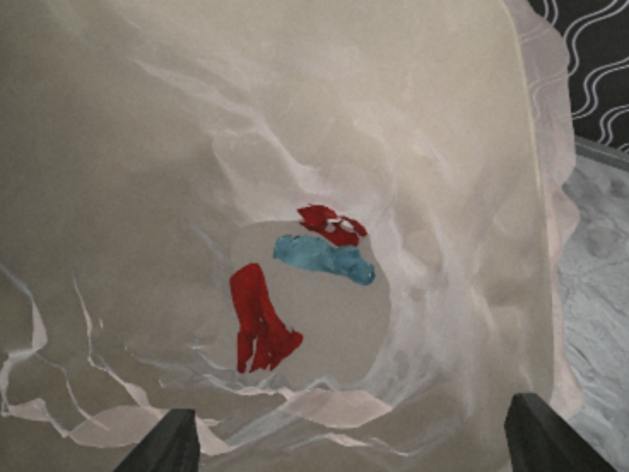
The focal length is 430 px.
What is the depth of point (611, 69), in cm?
38.9
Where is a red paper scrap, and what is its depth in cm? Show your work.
Location: (311, 221)
Opposite edges: (297, 210), (358, 239)
Size in pixels = sqrt((358 - 297)**2 + (239 - 210)**2) = 68 px
Actual size ~ 6.2 cm
Distance = focal length * actual size / size in pixels = 430 * 6.2 / 68 = 39.2 cm
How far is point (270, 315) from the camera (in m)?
0.360
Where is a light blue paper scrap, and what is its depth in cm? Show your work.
Location: (311, 255)
Opposite edges: (275, 243), (373, 269)
Size in pixels = sqrt((373 - 275)**2 + (269 - 243)**2) = 101 px
Actual size ~ 8.7 cm
Distance = focal length * actual size / size in pixels = 430 * 8.7 / 101 = 37.0 cm
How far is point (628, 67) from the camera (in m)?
0.381
